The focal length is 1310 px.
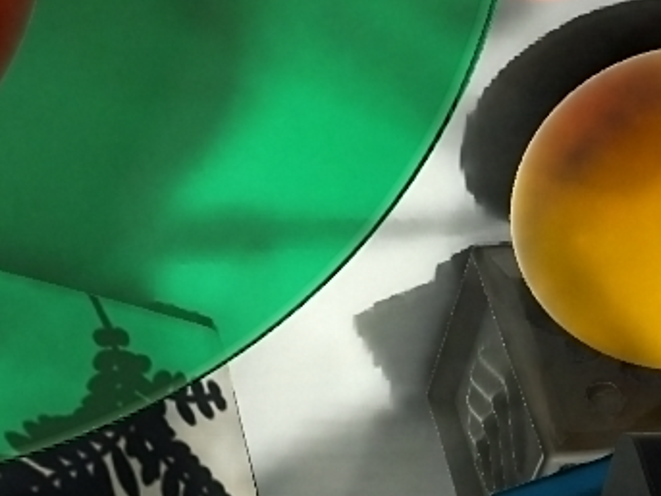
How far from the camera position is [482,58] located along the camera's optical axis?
243mm

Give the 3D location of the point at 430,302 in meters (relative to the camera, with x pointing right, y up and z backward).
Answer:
(0.022, -0.012, -0.294)

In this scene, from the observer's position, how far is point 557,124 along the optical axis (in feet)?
0.77

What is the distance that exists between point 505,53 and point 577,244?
0.133ft

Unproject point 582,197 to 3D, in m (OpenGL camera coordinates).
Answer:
(0.042, 0.008, -0.224)

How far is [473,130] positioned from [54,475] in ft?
0.34

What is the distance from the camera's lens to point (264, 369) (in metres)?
0.30

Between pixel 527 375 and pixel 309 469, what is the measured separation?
9.5cm

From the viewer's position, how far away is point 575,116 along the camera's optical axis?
231 mm

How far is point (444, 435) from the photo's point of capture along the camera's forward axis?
0.31m

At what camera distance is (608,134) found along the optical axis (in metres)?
0.22

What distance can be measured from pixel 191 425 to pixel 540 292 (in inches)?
2.80

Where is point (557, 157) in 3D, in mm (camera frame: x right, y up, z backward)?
(39, 16, -230)

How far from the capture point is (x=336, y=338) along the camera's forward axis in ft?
0.98

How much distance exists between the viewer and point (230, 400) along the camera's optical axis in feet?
0.88

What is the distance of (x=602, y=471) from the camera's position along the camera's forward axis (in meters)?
0.25

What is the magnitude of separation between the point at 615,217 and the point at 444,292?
77 millimetres
